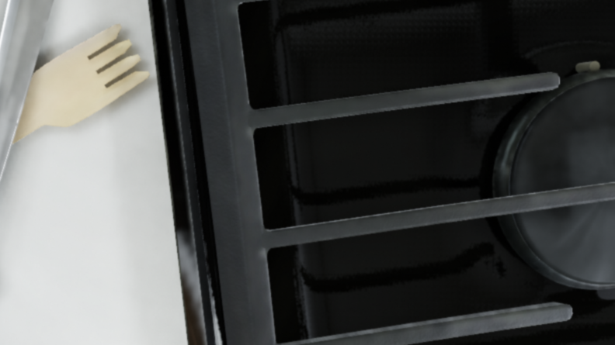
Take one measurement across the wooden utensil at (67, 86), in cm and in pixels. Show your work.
Real span ≈ 2.8 cm
Edge pixels: (52, 60), (86, 117)
Apparent span = √((86 - 52)² + (117 - 60)²) = 66 px
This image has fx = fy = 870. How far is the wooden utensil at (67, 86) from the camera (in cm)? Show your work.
Depth = focal length × real span / apparent span = 870 × 2.8 / 66 = 36.9 cm
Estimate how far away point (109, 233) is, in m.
0.392
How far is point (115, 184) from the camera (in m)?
0.389
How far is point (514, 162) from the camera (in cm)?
40.8
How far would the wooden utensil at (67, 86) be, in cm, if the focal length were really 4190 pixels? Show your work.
Depth = focal length × real span / apparent span = 4190 × 2.8 / 66 = 177.8 cm
